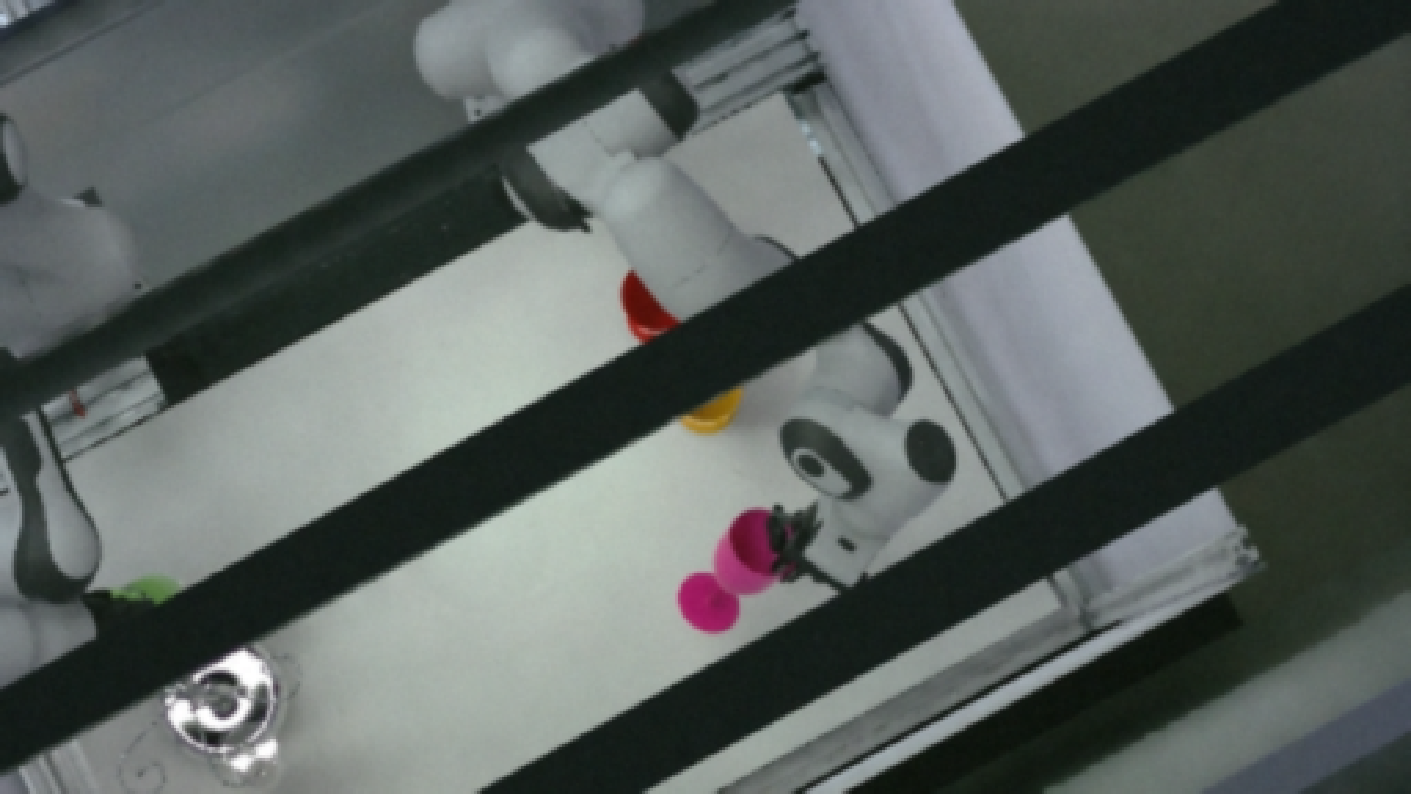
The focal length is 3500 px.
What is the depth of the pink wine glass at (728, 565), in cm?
389.5
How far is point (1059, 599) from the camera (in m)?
4.180
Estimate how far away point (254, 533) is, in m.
4.158
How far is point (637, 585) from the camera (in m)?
4.153
